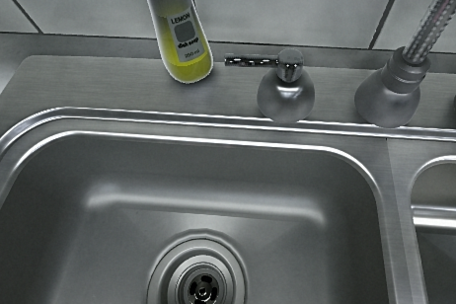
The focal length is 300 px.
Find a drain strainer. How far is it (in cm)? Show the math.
Position in the image: (203, 284)
Edge pixels: (187, 291), (219, 291)
Apparent span = 219 - 187 = 32 px
Real span ≈ 4.1 cm
Distance from the camera = focal length × real span / apparent span = 300 × 4.1 / 32 = 38.4 cm
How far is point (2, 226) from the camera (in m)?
0.282
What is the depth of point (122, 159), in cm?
35.3
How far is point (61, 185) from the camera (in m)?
0.351
